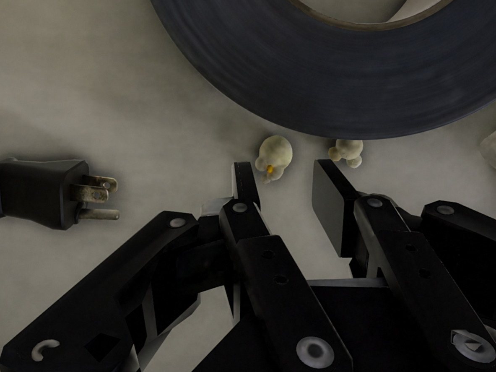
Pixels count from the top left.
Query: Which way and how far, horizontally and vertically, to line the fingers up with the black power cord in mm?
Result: 102 mm left and 8 mm down
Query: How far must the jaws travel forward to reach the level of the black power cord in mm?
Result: Approximately 7 mm
